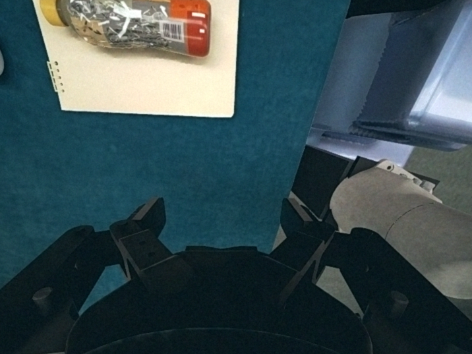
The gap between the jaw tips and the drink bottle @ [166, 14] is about 27.1 centimetres.
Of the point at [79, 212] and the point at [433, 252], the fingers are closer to the point at [433, 252].
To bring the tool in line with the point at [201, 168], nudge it left.
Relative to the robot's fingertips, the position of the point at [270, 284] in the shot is lower.
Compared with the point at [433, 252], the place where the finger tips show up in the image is higher.
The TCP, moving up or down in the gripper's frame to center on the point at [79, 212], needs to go 12.7 centimetres down.
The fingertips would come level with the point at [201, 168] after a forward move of 26.1 centimetres.
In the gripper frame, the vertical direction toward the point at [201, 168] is down.
